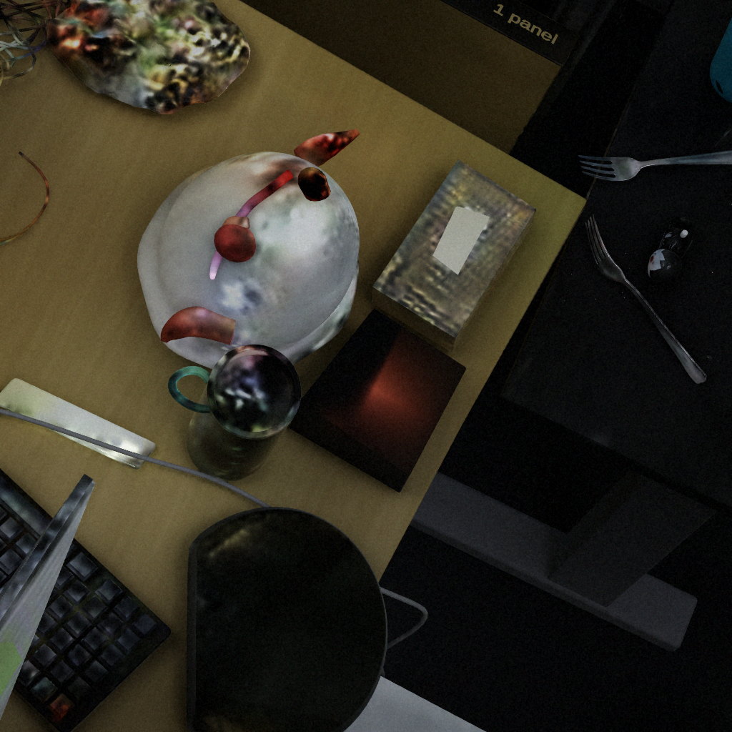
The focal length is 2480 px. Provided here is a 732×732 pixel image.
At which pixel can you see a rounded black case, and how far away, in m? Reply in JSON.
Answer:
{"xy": [293, 631], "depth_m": 2.035}

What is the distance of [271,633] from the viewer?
6.664 feet

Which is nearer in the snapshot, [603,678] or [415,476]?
[415,476]

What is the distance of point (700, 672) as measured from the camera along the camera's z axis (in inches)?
117.31

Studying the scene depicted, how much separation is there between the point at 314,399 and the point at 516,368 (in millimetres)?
233

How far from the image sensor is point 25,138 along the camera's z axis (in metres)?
2.209

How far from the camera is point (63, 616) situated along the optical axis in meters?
2.039

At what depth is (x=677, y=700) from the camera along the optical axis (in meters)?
2.960

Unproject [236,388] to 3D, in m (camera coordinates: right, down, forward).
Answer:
(-0.107, 0.019, 2.035)

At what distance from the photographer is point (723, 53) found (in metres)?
2.351

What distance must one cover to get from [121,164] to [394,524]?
40.6 cm

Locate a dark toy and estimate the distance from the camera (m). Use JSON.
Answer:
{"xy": [673, 238], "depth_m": 2.300}

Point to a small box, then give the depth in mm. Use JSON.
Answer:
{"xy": [495, 219], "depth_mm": 2226}

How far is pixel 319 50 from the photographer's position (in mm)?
2300

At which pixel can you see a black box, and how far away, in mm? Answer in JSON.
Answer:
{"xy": [377, 392], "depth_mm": 2131}

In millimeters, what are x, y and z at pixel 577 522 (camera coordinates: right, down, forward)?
(257, 190, 3014)

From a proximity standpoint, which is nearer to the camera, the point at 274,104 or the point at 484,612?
the point at 274,104

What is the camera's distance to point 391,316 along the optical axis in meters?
2.222

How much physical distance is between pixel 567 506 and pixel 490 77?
69.0 centimetres

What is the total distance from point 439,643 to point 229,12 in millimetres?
932

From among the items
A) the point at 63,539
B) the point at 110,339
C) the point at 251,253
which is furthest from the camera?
the point at 110,339
